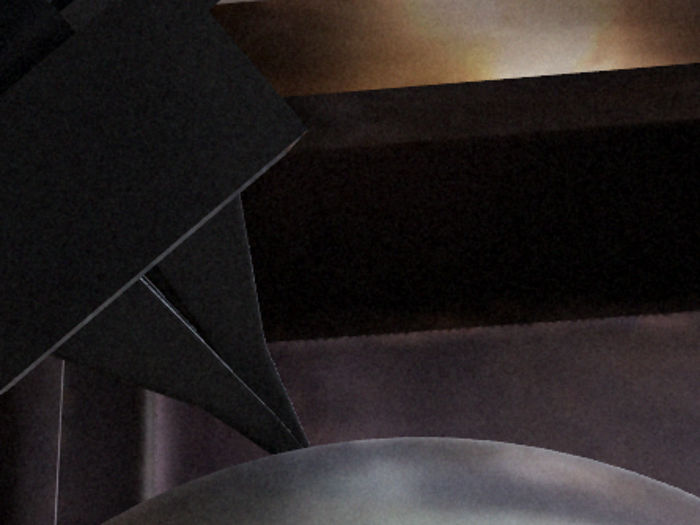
Q1. Estimate the distance from the camera to pixel (219, 348). Give it in inches. Return JSON.
A1. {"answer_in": 9.5}

Q2. Camera-to-pixel (633, 392) range? Give it in inches. Return JSON.
A2. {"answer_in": 17.7}

Q3. When you look at this picture and think about how far things are from the camera, which would you say is nearer, pixel (283, 409) or pixel (471, 13)? Return JSON.
A3. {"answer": "pixel (283, 409)"}

Q4. From this vantage point, how far off is pixel (652, 343)? Give it in inches. Return JSON.
A4. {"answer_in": 18.1}

Q5. Need depth of pixel (243, 271) from the camera. Give it in inches. Return JSON.
A5. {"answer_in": 9.3}

Q6. Give the 3D distance separating pixel (471, 13) and pixel (516, 91). Give it in inches. Return JSON.
A6. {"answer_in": 1.3}

